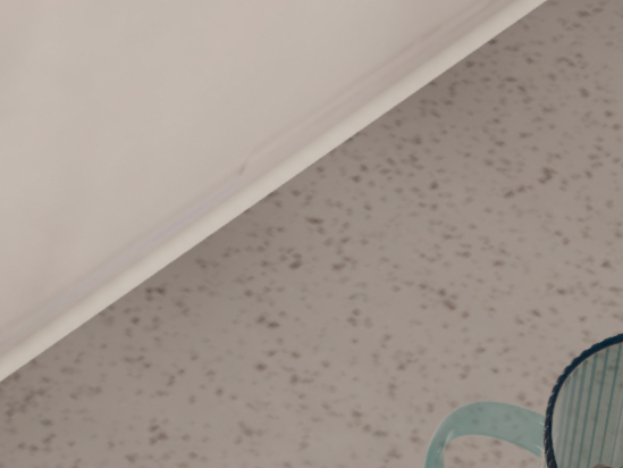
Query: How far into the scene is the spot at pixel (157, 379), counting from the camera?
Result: In this image, the depth of the spot at pixel (157, 379) is roughly 118.8cm.
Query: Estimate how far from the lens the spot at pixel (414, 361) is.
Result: From the viewpoint of this photo, the spot at pixel (414, 361) is 120.4cm away.
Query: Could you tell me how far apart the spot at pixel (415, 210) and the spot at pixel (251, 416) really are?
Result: The straight-line distance between the spot at pixel (415, 210) and the spot at pixel (251, 416) is 10.2cm.
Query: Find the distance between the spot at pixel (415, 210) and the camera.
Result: The distance from the camera to the spot at pixel (415, 210) comes out to 124.9cm.
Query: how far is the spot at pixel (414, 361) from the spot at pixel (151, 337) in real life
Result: Measured in 3D, the distance from the spot at pixel (151, 337) to the spot at pixel (414, 361) is 7.7cm.
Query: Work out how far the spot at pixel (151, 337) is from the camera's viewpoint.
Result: In this image, the depth of the spot at pixel (151, 337) is roughly 120.0cm.
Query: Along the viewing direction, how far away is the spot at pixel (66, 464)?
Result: From where the picture was taken, the spot at pixel (66, 464) is about 116.1cm away.
